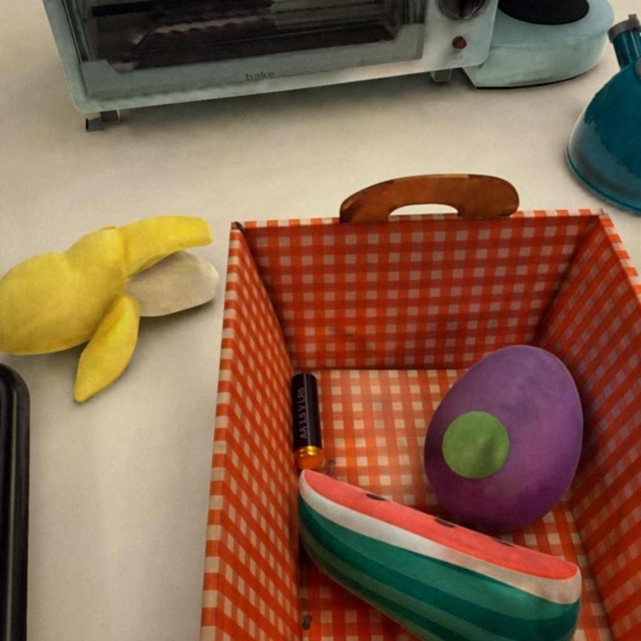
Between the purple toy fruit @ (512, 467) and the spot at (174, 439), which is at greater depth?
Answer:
The spot at (174, 439)
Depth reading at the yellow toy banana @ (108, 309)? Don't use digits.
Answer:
Three hundred seventy millimetres
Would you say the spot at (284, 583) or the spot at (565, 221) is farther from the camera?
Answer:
The spot at (565, 221)
